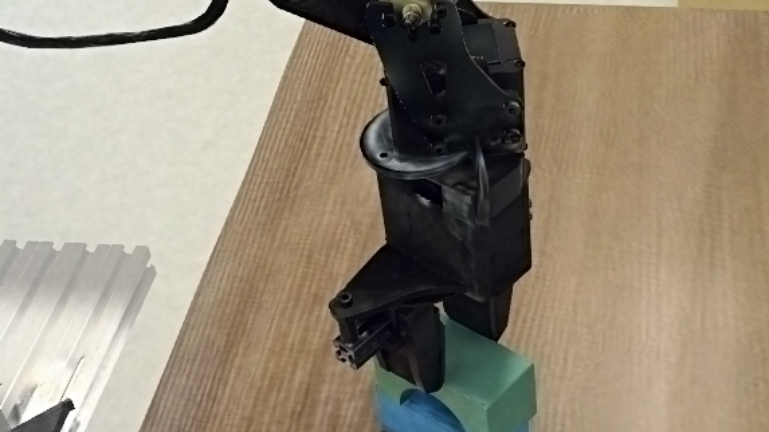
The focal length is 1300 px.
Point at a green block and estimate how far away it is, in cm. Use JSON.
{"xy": [486, 370], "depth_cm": 50.7}
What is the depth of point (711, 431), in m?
0.562
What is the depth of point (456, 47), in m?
0.392
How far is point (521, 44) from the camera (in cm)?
77.9
